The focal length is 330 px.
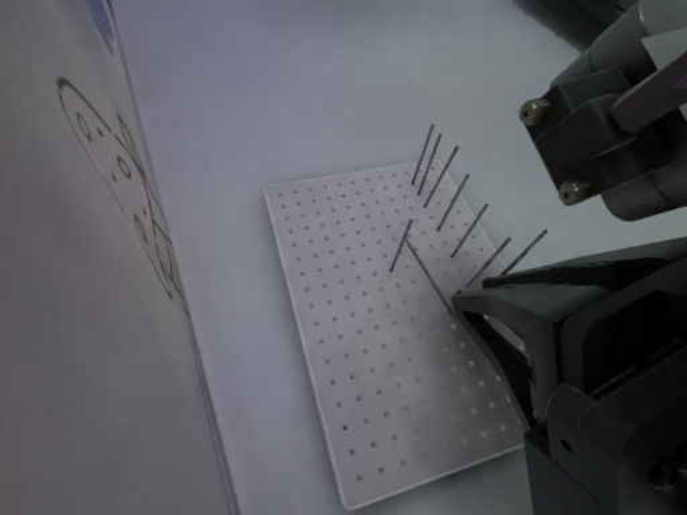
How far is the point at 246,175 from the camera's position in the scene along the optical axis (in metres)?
0.236

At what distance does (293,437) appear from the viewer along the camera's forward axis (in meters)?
0.155

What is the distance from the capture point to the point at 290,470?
14.8cm

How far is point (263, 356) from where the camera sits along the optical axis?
0.173 meters

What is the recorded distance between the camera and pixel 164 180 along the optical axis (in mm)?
228

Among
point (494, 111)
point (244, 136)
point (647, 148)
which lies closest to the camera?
point (647, 148)

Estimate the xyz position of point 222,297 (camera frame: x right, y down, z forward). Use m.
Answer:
(-0.068, 0.022, 0.188)

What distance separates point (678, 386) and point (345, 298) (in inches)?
5.41

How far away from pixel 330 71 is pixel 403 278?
0.736ft

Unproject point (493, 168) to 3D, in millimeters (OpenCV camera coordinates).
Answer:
(115, -69, 257)

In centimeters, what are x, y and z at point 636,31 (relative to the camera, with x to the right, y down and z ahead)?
(5.6, -4.3, 6.4)

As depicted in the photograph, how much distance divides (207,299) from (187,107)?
173mm

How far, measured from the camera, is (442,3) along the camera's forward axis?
39.8cm

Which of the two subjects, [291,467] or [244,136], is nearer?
[291,467]

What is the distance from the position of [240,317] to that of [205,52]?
26.6 cm

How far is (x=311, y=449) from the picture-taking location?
153 mm

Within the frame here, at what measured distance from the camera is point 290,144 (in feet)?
0.838

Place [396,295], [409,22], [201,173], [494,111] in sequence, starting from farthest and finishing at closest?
1. [409,22]
2. [494,111]
3. [201,173]
4. [396,295]

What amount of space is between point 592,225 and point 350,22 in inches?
12.25

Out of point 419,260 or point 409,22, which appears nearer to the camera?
point 419,260

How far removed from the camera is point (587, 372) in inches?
3.13

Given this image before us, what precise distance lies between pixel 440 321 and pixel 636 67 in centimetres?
13.1

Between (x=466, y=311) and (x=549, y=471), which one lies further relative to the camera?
(x=466, y=311)
